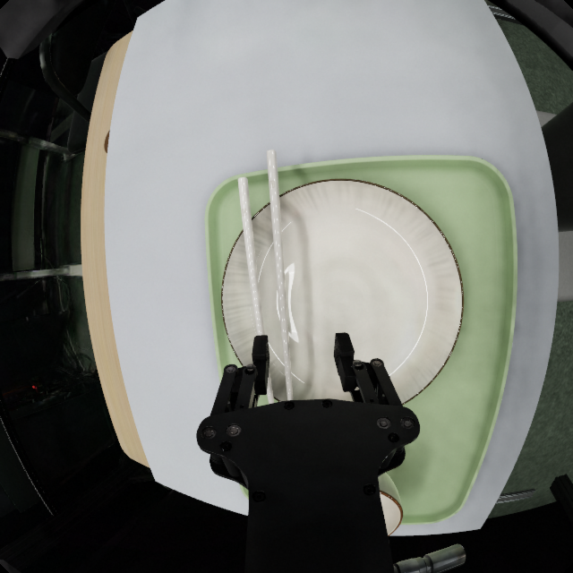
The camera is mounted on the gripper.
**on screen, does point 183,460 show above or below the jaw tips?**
In the image, point 183,460 is below the jaw tips.

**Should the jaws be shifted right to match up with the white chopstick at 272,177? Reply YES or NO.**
NO

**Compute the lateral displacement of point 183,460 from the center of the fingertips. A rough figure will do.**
About 15 cm to the left, I think.

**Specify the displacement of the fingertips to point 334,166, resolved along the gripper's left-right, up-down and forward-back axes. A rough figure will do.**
3 cm to the right, 10 cm up and 9 cm forward in the hand's frame.

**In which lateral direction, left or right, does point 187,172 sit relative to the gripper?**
Left.

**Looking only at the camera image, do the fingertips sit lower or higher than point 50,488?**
The fingertips are higher in the camera image.

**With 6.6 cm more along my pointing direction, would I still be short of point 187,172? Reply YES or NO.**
YES

